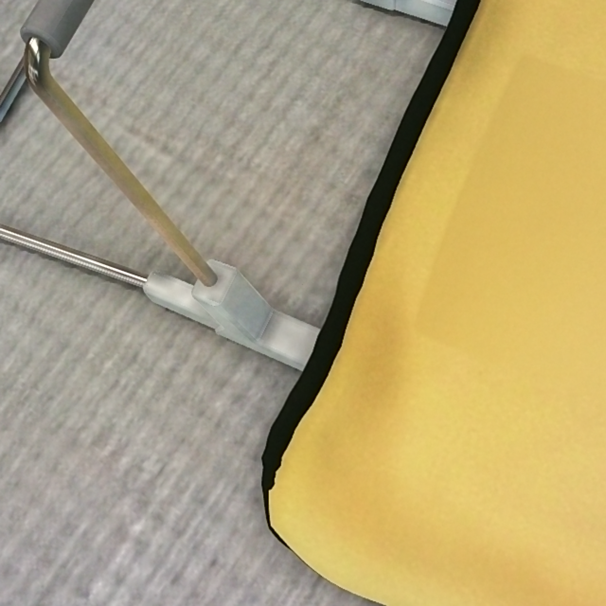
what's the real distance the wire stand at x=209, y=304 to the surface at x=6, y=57 ~16.2 cm
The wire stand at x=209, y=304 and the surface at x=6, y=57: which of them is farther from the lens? The surface at x=6, y=57
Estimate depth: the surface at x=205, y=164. ~31.1 cm
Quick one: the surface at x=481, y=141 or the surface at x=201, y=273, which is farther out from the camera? The surface at x=481, y=141
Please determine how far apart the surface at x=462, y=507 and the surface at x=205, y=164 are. ~15.2 cm
